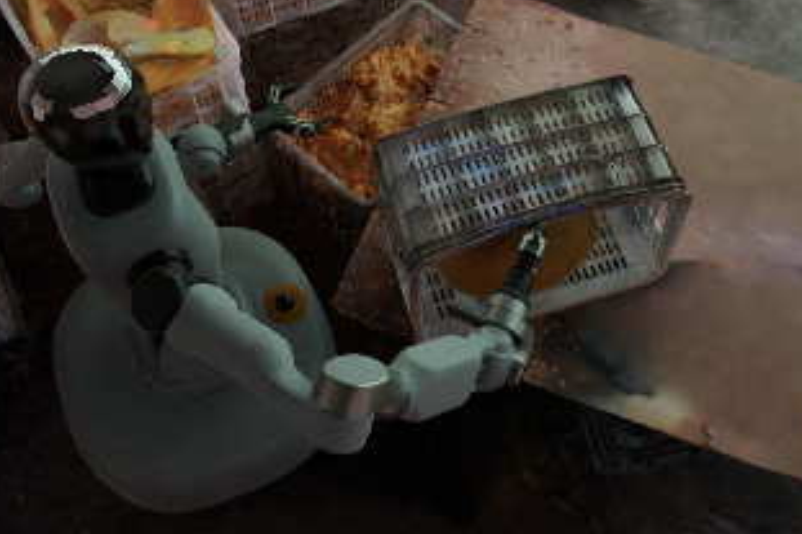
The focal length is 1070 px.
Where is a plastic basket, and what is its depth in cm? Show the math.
Pixel: (413, 212)
Endpoints: (389, 245), (672, 164)
Apparent size = √((672 − 389)² + (245 − 164)²) = 294 px
Actual size ≈ 53.3 cm
Depth = focal length × actual size ÷ apparent size = 1070 × 53.3 ÷ 294 = 194.0 cm
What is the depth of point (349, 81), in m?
2.59
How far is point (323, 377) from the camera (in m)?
1.42
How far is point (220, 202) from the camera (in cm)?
253.7
